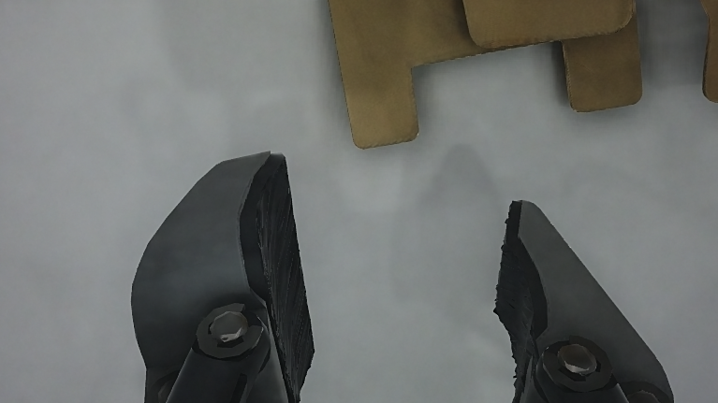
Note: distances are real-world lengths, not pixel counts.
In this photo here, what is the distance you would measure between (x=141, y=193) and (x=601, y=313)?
142mm

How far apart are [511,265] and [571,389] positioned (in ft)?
0.11

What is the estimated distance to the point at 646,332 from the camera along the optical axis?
19.1 centimetres

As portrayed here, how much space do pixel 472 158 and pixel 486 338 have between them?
6.2 cm

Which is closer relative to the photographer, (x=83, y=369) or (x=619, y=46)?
(x=619, y=46)

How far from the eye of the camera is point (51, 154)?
0.600 ft

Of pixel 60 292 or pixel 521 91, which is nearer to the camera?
pixel 521 91

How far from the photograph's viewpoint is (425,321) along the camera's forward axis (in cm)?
19.4

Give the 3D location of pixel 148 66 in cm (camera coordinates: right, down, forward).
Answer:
(-6.2, -4.0, 17.2)

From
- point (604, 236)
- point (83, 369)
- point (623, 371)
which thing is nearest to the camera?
point (623, 371)

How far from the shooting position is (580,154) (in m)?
0.17

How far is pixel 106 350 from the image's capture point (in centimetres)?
20.5

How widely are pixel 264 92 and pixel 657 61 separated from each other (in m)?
0.11

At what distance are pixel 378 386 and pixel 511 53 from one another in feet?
0.39

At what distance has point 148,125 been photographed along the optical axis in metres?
0.18

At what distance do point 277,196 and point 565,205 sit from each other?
111mm

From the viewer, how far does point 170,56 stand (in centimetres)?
17.1

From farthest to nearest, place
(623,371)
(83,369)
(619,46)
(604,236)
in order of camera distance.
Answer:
(83,369), (604,236), (619,46), (623,371)

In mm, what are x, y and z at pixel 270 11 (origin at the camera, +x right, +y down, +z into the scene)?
(-25, -54, 165)

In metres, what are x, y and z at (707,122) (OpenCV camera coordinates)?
(0.100, -0.023, 0.168)

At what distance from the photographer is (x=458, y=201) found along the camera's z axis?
0.18m

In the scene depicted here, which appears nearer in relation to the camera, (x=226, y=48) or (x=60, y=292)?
(x=226, y=48)

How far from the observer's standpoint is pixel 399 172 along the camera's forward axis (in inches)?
7.02
